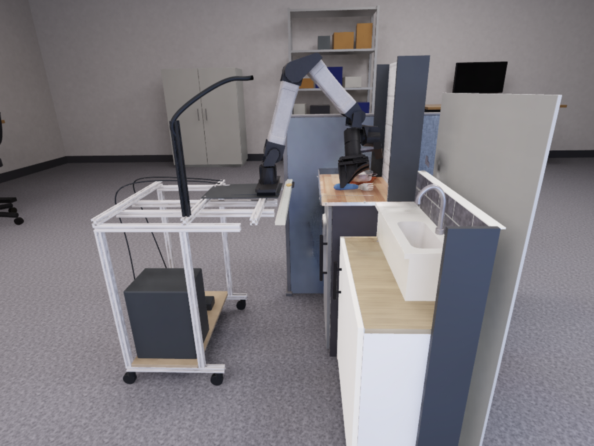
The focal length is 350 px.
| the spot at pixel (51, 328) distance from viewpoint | 150.3 cm. |
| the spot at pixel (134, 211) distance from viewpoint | 112.4 cm. |
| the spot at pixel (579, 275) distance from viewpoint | 184.7 cm. |
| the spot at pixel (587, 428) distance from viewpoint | 102.4 cm. |
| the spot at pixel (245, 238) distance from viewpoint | 239.4 cm. |
